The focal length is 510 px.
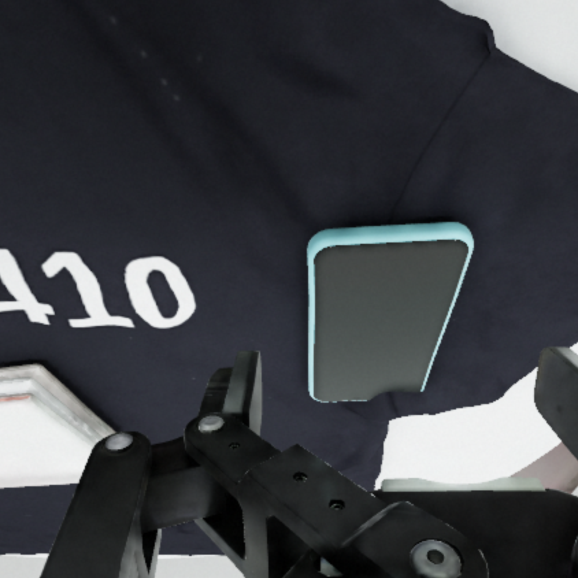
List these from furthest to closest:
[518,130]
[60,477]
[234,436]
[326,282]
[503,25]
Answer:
[60,477] > [326,282] > [518,130] > [503,25] > [234,436]

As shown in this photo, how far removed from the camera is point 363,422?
357mm

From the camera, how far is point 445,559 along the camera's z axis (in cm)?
6.5

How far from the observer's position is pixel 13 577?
0.966 meters

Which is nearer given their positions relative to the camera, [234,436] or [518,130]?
[234,436]

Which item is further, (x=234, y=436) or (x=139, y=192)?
(x=139, y=192)

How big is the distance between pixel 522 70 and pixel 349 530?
0.157 m

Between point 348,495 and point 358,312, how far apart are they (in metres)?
0.165

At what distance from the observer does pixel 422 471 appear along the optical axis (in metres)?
0.457

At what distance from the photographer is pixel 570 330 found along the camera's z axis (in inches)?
10.56

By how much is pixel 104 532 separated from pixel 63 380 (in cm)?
26.0

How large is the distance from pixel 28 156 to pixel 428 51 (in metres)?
0.145

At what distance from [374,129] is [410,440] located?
0.955 feet

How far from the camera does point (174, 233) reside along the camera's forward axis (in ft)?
0.728

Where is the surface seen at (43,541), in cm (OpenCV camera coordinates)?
(-30.4, 31.4, 62.2)

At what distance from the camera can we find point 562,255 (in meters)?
0.229

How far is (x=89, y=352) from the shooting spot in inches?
11.56

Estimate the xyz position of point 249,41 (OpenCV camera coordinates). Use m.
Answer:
(-0.012, -0.076, 0.160)

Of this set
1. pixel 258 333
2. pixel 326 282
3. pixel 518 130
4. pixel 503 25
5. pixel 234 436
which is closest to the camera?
pixel 234 436

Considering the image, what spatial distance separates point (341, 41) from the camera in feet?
0.523

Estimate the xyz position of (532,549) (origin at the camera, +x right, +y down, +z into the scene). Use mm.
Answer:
(39, 42, 79)

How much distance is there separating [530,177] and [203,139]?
4.97 inches

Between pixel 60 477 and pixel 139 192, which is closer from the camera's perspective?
pixel 139 192
